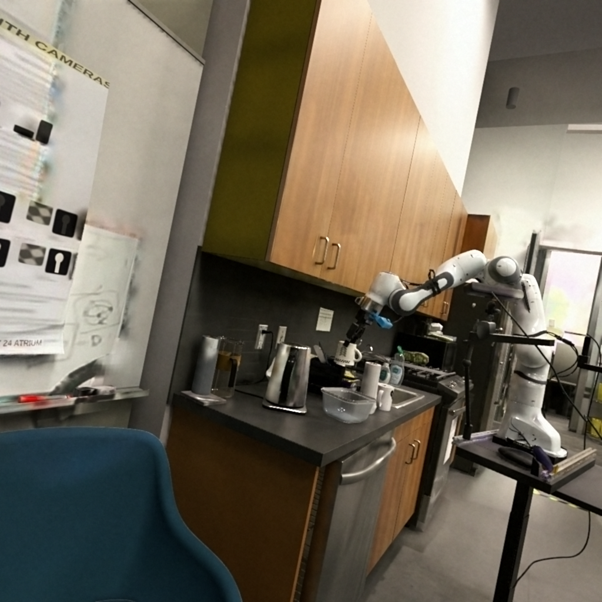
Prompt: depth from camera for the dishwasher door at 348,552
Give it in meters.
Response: 1.40 m.

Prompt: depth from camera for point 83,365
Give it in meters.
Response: 1.28 m.

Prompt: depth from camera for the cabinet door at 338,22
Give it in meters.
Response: 1.38 m.

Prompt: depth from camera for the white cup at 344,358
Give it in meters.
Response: 1.63 m.

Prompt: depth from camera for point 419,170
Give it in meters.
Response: 2.41 m.

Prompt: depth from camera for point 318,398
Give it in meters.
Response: 1.77 m.

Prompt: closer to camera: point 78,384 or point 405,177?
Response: Point 78,384.

